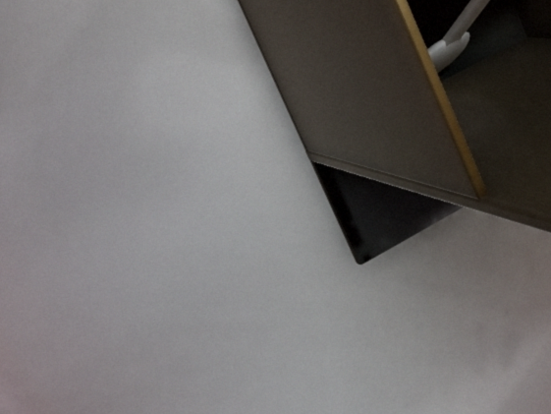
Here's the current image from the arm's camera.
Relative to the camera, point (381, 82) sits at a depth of 26.7 centimetres.
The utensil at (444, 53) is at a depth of 31.9 centimetres.
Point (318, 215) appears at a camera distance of 33.7 centimetres.
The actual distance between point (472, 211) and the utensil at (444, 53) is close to 5.7 centimetres.
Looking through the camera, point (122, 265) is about 31.9 centimetres away.
